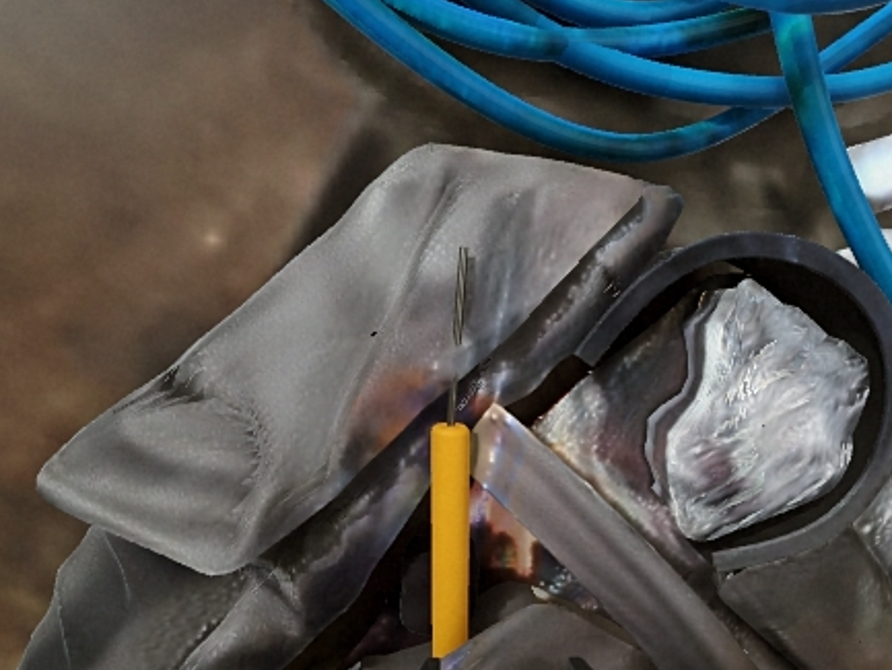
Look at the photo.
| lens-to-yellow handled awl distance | 0.15 metres |
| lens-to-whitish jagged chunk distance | 0.16 metres |
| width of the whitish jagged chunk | 0.07 metres |
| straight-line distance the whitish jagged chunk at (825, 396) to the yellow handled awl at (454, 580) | 0.14 metres |
